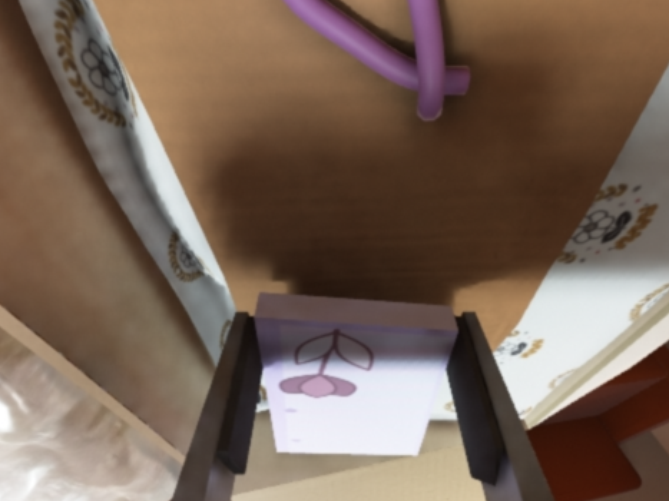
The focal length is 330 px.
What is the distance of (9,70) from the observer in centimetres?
8.6

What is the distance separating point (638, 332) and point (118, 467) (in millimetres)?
295

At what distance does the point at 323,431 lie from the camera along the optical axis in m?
0.180

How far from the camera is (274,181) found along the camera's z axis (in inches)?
4.29

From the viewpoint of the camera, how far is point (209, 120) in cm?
9.5

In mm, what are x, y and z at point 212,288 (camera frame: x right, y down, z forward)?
(-69, 21, 191)

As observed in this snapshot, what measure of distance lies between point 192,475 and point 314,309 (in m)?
0.050

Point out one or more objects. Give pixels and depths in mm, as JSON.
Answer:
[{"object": "lilac notepad", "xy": [354, 395], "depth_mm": 143}, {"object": "purple loop band", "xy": [450, 80], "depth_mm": 76}]

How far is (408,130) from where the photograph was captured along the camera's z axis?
0.310 ft

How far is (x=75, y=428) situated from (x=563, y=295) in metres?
0.245

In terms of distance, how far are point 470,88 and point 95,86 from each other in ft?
0.361

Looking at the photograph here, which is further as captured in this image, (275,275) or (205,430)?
(275,275)

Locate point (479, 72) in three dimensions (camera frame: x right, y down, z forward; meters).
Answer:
(0.037, -0.046, 0.083)

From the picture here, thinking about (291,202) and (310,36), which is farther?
(291,202)

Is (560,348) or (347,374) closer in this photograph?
(347,374)

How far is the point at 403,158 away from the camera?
0.331ft

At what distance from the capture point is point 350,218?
119 millimetres

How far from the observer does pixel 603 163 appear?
0.325 feet
